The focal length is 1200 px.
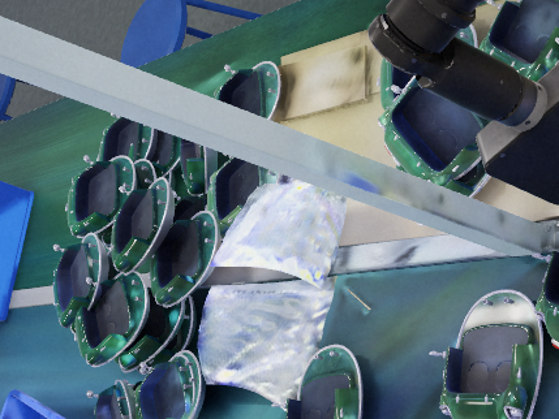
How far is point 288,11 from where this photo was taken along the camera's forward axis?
2113mm

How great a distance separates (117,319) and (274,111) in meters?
0.440

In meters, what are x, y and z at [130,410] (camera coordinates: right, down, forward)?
(-0.247, 0.335, 2.004)

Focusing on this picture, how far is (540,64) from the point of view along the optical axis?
1.492 m

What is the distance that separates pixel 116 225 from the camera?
81.85 inches

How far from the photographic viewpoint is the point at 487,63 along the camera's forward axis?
1.027 meters

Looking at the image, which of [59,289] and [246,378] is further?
[59,289]

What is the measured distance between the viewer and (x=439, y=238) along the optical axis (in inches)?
64.46

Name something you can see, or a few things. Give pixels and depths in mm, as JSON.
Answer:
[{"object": "green toy vehicle", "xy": [93, 332], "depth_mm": 2059}, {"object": "grey metal post", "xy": [361, 173], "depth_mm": 1322}]

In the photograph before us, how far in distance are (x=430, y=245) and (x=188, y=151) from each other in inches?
25.76

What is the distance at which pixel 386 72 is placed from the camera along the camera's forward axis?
1728mm

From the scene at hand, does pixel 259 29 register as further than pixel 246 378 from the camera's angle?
Yes

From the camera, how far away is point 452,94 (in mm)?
1023

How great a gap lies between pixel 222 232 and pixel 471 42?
55.5cm

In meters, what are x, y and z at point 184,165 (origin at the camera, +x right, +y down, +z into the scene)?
(-0.169, -0.078, 2.139)

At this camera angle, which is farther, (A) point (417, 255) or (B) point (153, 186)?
(B) point (153, 186)

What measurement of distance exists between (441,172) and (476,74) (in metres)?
0.542

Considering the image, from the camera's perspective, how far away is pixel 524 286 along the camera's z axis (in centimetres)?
150.1
